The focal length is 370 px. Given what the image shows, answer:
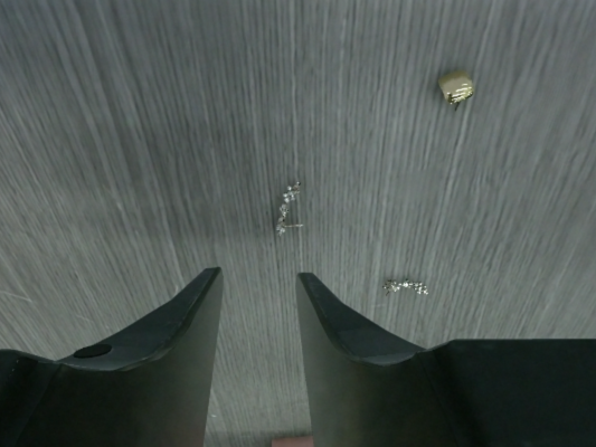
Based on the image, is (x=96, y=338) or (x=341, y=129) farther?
(x=96, y=338)

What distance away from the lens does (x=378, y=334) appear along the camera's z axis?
8.6cm

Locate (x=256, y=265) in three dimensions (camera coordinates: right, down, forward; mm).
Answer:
(-22, 22, 197)

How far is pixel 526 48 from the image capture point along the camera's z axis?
0.14 meters

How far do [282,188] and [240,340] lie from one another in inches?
4.39

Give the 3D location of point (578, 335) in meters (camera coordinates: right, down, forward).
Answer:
(0.171, 0.069, 0.239)

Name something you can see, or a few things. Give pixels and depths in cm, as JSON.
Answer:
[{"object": "silver earring", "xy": [419, 287], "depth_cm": 20.6}, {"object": "small gold jewelry", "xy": [453, 88], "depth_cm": 14.1}]

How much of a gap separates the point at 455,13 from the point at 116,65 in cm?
12.4

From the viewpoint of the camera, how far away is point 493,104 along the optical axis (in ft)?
0.50

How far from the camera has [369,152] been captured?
6.39 inches

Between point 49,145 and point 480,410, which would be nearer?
point 480,410

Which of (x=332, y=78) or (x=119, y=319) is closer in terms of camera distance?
(x=332, y=78)

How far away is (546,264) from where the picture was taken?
203mm

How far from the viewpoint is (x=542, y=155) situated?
167 mm

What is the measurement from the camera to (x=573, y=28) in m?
0.14

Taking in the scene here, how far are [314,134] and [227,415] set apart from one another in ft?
0.75

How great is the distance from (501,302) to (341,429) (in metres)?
0.18

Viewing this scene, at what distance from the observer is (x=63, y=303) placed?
0.21 metres
